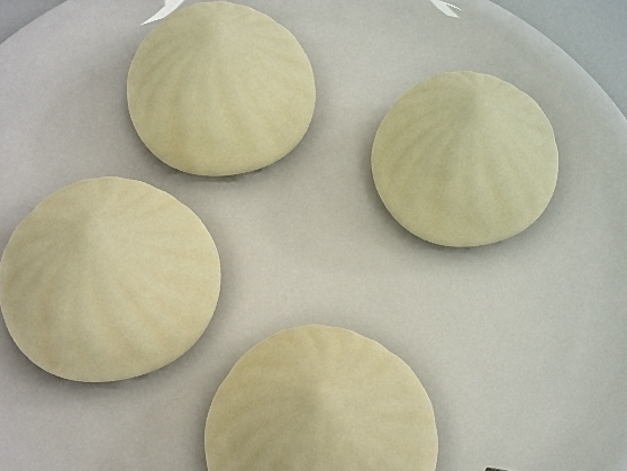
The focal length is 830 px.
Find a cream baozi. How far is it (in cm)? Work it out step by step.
Pixel: (287, 437)
Edges: (204, 432), (437, 432)
Apparent span = 437 − 204 = 233 px
Actual span ≈ 7.9 cm
Depth = focal length × actual span / apparent span = 830 × 7.9 / 233 = 28.1 cm
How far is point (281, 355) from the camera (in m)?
0.280
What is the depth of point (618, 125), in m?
0.358
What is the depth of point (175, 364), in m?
0.319
